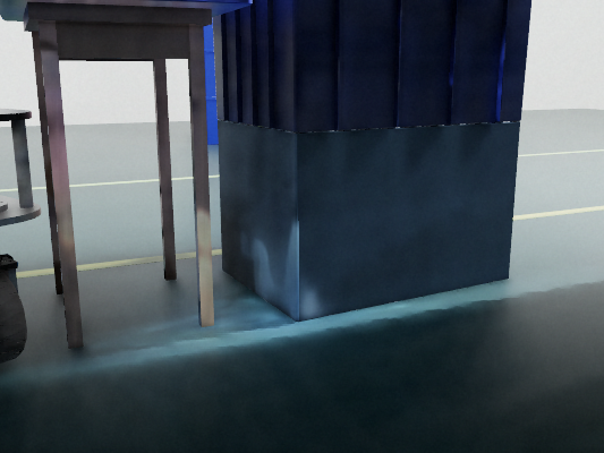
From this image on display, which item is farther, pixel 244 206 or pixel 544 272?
pixel 544 272

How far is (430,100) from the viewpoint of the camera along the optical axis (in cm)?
125.4

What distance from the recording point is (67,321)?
1093 millimetres

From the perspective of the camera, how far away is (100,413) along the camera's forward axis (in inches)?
35.22

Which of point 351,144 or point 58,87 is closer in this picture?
point 58,87

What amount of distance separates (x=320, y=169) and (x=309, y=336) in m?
0.299

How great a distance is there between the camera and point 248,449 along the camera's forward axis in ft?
2.658

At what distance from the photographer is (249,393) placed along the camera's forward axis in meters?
0.949

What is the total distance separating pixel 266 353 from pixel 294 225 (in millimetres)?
237

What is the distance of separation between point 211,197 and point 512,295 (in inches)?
52.65

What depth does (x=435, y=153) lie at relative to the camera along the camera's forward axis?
50.76 inches

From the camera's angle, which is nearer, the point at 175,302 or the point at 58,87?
the point at 58,87

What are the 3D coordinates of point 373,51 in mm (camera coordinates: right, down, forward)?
(128, -315, 1170)

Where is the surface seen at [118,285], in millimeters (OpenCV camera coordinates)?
(-402, 130, 1427)

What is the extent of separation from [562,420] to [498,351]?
223 millimetres

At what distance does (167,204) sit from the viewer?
56.08 inches

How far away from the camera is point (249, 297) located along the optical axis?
1353mm
